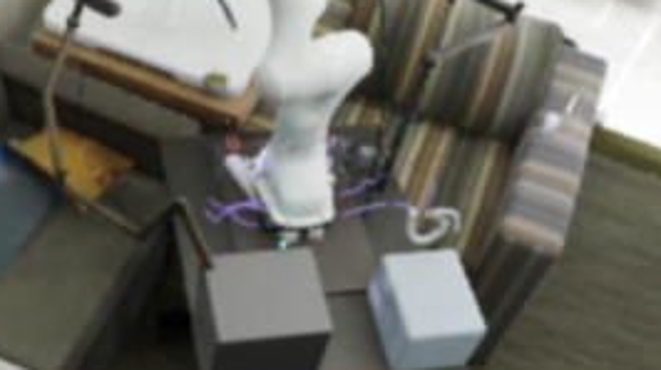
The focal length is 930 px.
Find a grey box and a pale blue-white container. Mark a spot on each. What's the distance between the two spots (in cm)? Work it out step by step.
Grey box: at (279, 294), depth ~ 169.6 cm
Pale blue-white container: at (418, 301), depth ~ 183.2 cm
Difference in the image plane ~ 28.6 cm
Depth difference = 183.2 - 169.6 = 13.6 cm
Distance = sqrt(difference in the image plane**2 + depth difference**2) = sqrt(28.6**2 + 13.6**2) = 31.7 cm
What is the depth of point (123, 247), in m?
2.381
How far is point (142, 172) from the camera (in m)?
2.533
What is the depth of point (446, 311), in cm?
182.3
